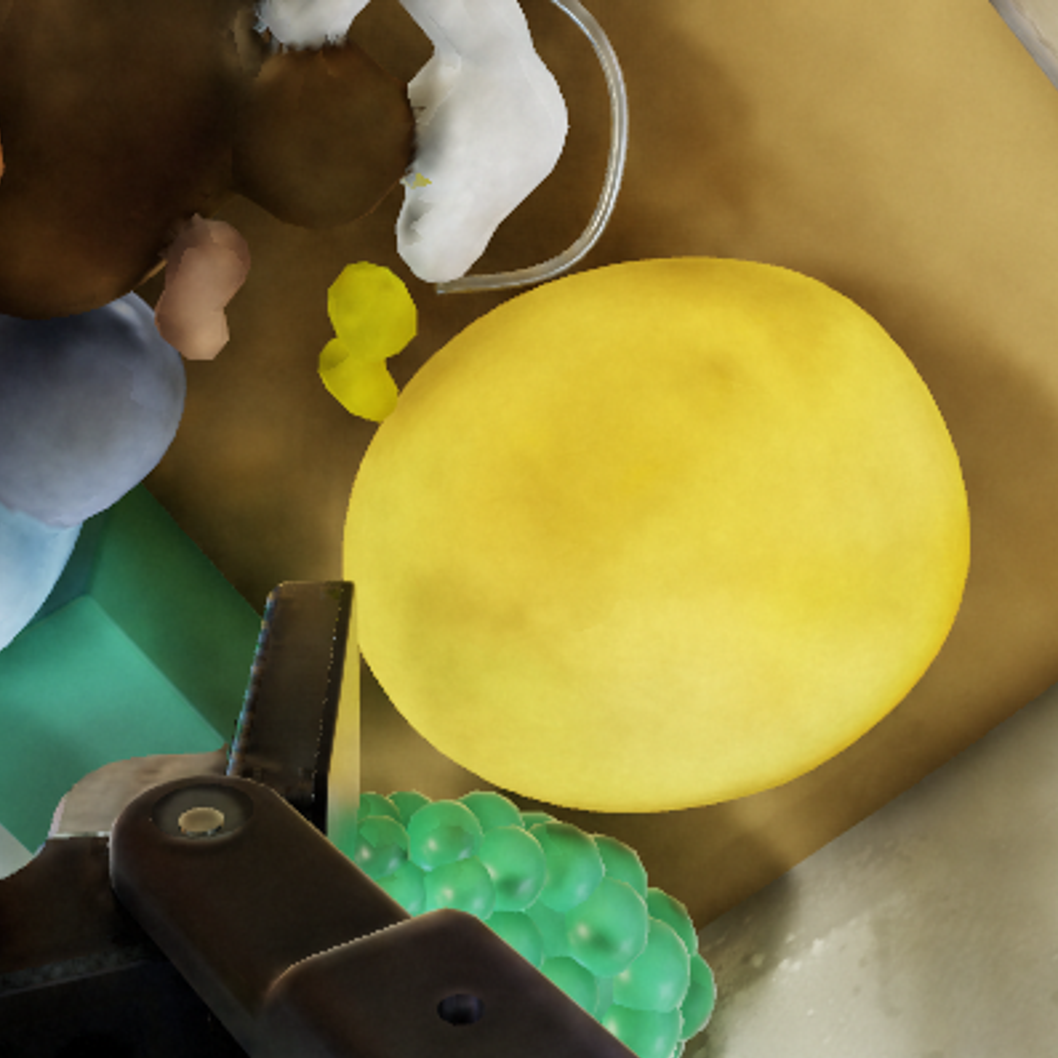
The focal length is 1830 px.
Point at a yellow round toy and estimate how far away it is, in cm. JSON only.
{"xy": [683, 539], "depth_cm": 16.6}
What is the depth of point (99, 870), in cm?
12.0
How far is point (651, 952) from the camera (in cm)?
22.4
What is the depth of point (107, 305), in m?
0.18
